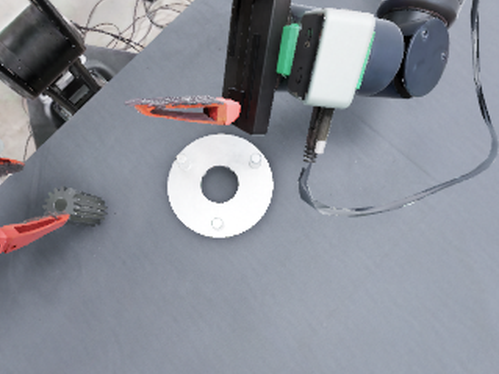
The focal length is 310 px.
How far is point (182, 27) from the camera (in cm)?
45.6
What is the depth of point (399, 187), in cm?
39.0
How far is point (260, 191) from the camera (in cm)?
39.6
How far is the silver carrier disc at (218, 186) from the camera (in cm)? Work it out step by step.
Actual span ~ 13.6 cm
Edge pixels: (167, 186), (271, 186)
Apparent span = 271 - 167 = 104 px
Distance from the camera = focal length * actual span / apparent span = 310 * 13.6 / 104 = 40.5 cm
